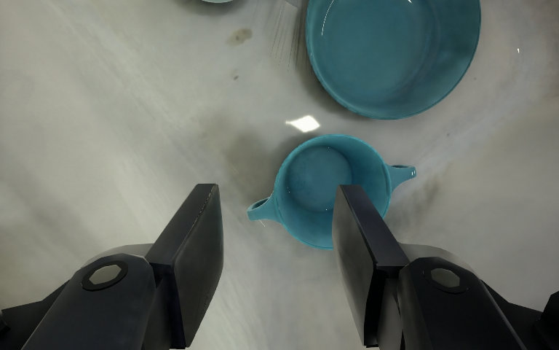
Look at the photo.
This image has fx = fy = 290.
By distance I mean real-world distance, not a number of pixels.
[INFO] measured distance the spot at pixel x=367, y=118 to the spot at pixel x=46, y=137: 25.7 centimetres
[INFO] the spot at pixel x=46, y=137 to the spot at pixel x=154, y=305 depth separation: 8.7 centimetres
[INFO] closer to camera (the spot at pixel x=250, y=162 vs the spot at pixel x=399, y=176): the spot at pixel x=399, y=176
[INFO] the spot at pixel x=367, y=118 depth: 29.1 centimetres
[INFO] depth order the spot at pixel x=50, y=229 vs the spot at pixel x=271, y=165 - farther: the spot at pixel x=271, y=165
